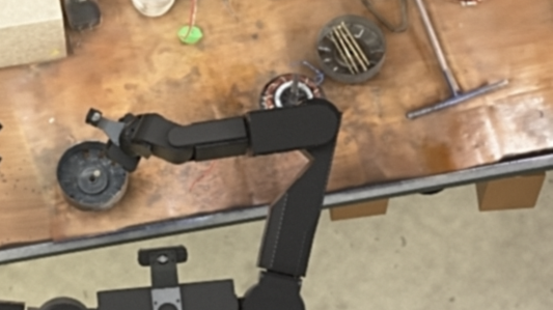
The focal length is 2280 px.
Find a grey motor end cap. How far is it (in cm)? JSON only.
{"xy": [331, 63], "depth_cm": 465.5}
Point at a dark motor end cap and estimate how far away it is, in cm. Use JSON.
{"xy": [81, 173], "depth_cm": 456.1}
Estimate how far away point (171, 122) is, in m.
4.312
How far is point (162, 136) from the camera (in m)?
4.302
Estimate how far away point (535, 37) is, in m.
4.680
